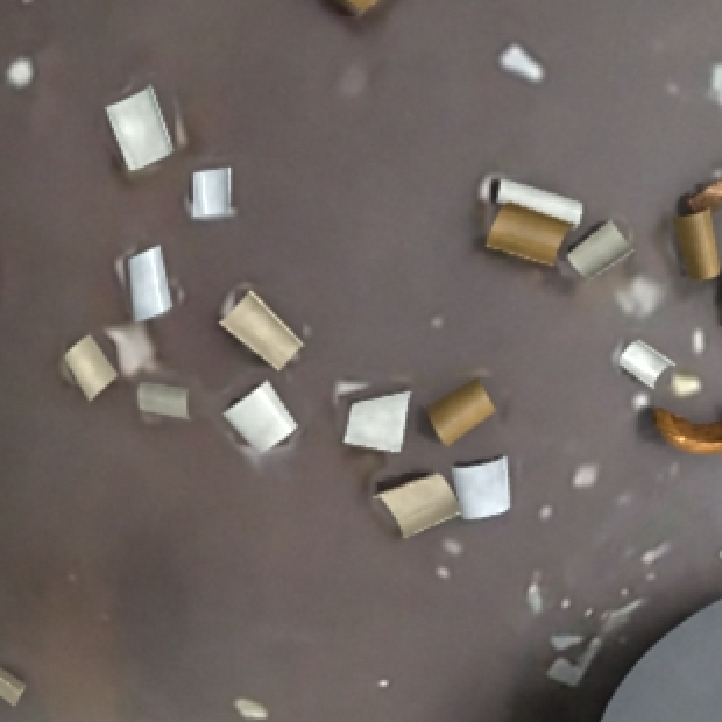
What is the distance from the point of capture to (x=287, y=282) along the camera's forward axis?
187 mm

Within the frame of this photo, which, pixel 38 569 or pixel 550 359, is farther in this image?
pixel 38 569

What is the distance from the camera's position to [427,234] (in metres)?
0.182

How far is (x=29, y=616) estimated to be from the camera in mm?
219

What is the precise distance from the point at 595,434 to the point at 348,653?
0.337 feet

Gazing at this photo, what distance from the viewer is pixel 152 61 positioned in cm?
17.5

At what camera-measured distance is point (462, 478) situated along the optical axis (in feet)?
0.637

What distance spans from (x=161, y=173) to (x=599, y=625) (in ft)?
0.607

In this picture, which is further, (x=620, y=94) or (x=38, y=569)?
(x=38, y=569)

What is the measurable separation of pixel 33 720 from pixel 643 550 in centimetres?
22.8

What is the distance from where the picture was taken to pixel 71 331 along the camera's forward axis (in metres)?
0.194

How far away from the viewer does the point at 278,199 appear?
0.182 m

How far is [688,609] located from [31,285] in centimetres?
22.2

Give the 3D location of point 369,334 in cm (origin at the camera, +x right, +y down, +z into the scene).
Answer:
(0.2, -0.7, 18.9)

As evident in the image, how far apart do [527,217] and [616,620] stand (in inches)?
5.01

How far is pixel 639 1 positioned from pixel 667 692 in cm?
19.7

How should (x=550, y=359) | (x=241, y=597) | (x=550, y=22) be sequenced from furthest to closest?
(x=241, y=597)
(x=550, y=359)
(x=550, y=22)

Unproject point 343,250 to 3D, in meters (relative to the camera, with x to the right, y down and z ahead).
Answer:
(-0.005, -0.028, 0.184)

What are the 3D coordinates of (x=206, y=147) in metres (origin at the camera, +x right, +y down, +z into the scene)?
(-0.040, -0.055, 0.180)

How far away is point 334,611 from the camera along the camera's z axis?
21.1cm

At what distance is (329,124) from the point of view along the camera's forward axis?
177 millimetres

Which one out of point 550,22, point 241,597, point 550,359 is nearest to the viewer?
point 550,22
